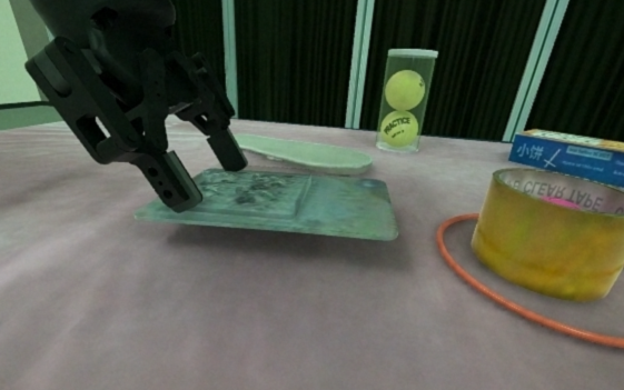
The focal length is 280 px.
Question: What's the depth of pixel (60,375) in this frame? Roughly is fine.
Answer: around 5 inches

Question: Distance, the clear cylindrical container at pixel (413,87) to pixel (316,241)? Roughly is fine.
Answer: around 14 inches

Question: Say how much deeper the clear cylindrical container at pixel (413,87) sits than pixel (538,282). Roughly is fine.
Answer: around 11 inches

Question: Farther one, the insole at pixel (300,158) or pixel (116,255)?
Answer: the insole at pixel (300,158)

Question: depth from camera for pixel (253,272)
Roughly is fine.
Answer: around 7 inches

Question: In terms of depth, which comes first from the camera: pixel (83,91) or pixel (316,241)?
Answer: pixel (83,91)

